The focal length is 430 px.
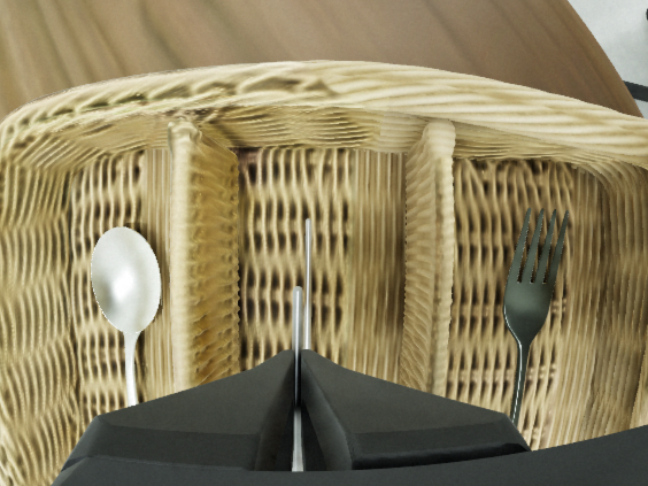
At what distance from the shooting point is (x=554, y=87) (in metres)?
0.187

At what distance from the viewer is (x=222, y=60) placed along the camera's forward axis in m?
0.199

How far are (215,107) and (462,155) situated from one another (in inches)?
4.20

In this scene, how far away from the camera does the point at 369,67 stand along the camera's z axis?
4.84 inches

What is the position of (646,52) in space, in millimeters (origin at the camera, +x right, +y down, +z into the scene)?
(900, -538, 868)

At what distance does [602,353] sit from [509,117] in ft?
0.427

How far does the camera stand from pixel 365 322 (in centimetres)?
18.9

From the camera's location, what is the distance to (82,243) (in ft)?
0.634

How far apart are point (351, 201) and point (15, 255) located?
153mm

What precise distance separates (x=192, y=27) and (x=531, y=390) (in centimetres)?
25.2

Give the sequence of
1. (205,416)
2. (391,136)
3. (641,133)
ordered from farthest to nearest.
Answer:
(391,136) → (641,133) → (205,416)

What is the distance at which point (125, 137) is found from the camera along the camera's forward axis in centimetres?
16.5

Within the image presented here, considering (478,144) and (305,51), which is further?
(305,51)

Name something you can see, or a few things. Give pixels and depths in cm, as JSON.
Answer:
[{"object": "dark metal fork", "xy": [523, 309], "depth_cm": 17.9}, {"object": "silver spoon", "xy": [139, 276], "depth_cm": 19.2}]

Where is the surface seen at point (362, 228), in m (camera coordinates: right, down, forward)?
(0.017, -0.007, 0.185)

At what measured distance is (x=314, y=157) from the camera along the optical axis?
184mm

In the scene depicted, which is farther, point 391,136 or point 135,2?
point 135,2

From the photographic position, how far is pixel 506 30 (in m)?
0.188
